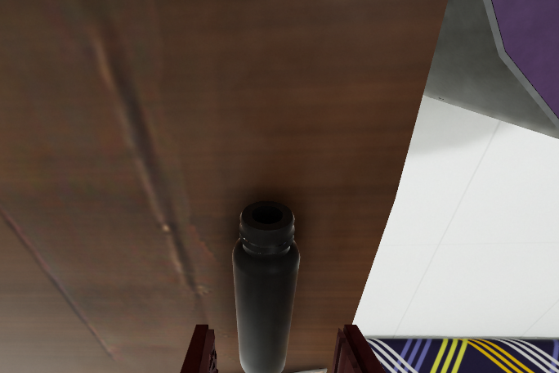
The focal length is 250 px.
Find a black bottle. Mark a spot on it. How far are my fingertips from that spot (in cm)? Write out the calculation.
Where the fingertips would meet: pixel (275, 352), depth ≈ 8.3 cm
Black bottle: pixel (266, 242), depth ≈ 7.1 cm
Ahead = object depth - fingertip depth = 7.1 - 8.3 = -1.2 cm
Right of the fingertips ≈ -0.4 cm
Down from the fingertips ≈ -3.8 cm
Distance = √(ahead² + right² + down²) = √((-1.2)² + (-0.4)² + (-3.8)²) = 4.0 cm
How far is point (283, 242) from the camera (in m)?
0.072
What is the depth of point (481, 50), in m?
0.148
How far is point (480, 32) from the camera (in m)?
0.141
